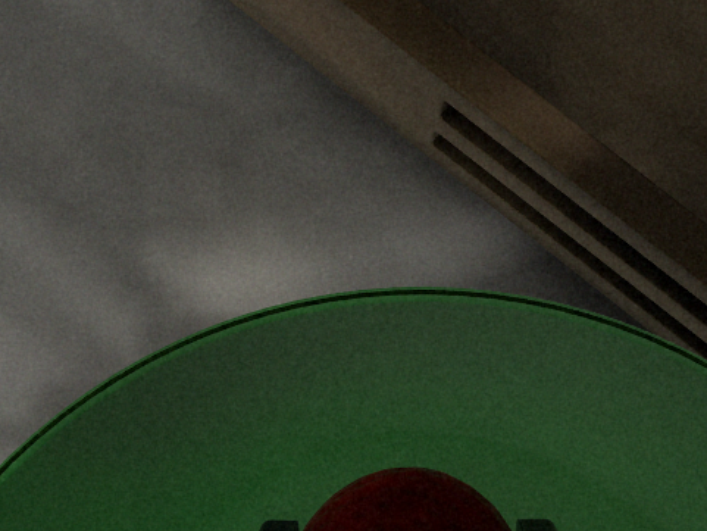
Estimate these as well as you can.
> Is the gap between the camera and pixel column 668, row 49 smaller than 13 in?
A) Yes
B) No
A) Yes
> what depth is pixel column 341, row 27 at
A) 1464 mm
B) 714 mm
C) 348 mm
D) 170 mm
D) 170 mm
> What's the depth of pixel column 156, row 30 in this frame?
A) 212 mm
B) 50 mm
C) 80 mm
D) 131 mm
A) 212 mm
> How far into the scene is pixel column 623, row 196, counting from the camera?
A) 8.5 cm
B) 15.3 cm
B) 15.3 cm
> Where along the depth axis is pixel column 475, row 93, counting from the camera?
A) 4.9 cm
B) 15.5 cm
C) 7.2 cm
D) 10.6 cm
B) 15.5 cm
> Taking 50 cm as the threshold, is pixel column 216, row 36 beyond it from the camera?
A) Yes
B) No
B) No
